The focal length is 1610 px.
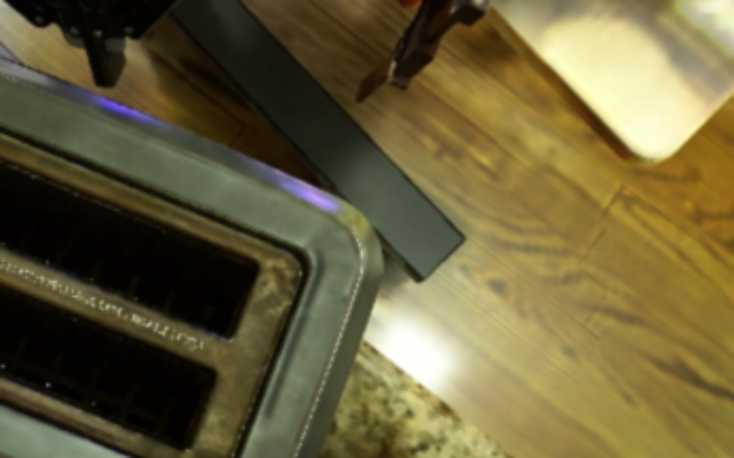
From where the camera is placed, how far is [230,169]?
75.2cm

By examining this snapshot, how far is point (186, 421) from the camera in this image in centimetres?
90.2

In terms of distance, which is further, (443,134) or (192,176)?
(443,134)

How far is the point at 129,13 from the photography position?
79.8 centimetres

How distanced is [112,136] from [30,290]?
0.08 m

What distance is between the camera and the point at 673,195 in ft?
6.54

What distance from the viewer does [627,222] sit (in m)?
1.98

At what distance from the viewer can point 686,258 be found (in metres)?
1.98

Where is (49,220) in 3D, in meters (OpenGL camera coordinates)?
(-0.178, 0.004, -0.894)

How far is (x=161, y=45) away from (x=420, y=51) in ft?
2.82

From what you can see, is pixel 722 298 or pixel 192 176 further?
pixel 722 298

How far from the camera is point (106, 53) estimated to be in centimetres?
82.9

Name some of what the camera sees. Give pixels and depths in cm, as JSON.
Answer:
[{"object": "silver toaster", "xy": [49, 298], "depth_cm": 73.7}]

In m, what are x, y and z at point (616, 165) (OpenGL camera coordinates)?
(0.303, 0.078, -1.984)

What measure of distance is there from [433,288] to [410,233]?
0.403 ft

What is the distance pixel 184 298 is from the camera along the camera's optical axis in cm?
91.3

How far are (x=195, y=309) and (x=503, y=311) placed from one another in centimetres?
104.5
